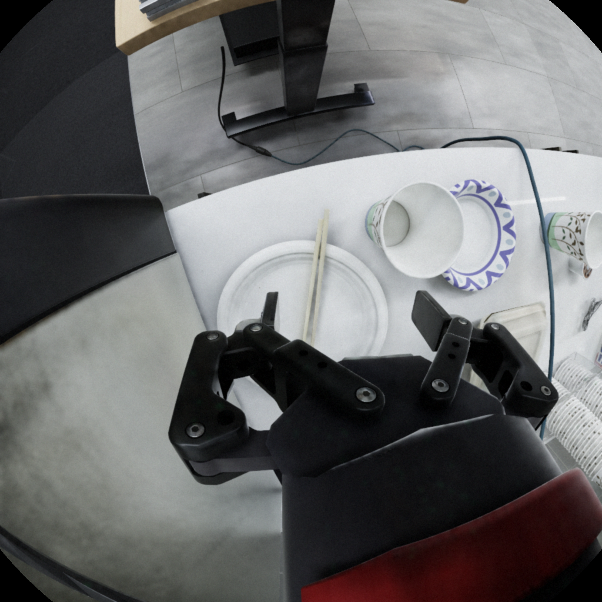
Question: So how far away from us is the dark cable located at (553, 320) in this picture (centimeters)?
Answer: 25.8 cm.

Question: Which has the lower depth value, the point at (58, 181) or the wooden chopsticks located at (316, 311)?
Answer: Going with the wooden chopsticks located at (316, 311).

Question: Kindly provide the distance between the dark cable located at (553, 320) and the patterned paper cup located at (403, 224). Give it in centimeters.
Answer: 26.2 cm or so.

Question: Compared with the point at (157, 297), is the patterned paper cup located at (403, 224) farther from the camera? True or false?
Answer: True

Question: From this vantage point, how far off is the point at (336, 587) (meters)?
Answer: It's about 0.022 m away.

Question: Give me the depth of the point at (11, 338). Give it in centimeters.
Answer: I'd say 8.3 cm.

